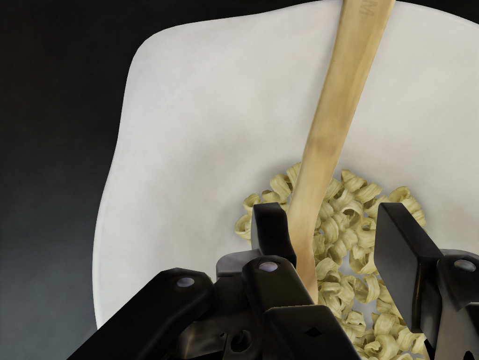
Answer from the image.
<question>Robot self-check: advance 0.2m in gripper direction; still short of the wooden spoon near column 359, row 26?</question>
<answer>No</answer>
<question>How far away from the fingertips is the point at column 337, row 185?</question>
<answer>0.245m</answer>
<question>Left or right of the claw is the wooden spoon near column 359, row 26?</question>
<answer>Right</answer>
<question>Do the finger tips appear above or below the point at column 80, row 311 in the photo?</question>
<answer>Above</answer>
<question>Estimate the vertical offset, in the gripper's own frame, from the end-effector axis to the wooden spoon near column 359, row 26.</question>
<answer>Up by 0.048m</answer>
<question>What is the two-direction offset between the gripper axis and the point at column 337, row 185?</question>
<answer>Right by 0.055m and down by 0.076m</answer>
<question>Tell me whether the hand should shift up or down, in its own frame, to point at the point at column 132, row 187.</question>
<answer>Down</answer>
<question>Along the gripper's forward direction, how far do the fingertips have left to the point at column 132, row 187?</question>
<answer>0.112m</answer>
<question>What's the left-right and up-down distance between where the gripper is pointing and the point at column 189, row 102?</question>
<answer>Left by 0.049m and up by 0.007m</answer>
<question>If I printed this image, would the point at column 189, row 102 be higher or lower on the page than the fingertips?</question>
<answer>Higher</answer>
